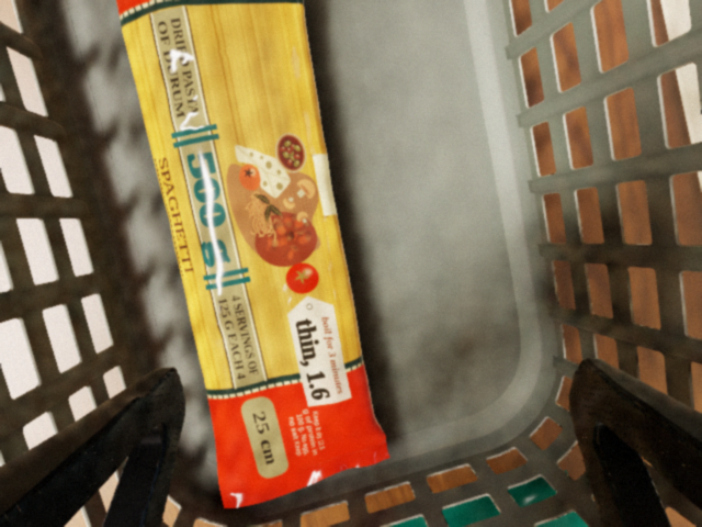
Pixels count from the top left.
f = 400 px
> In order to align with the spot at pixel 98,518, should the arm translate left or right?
Left.
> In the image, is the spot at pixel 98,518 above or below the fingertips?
Below.
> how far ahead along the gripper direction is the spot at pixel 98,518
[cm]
Around 1.8 centimetres.
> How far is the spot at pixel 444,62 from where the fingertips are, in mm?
Around 196 millimetres.
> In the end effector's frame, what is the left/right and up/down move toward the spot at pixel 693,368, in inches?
Right 9.5 inches, down 5.2 inches.
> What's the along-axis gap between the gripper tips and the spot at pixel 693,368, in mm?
Around 162 millimetres.
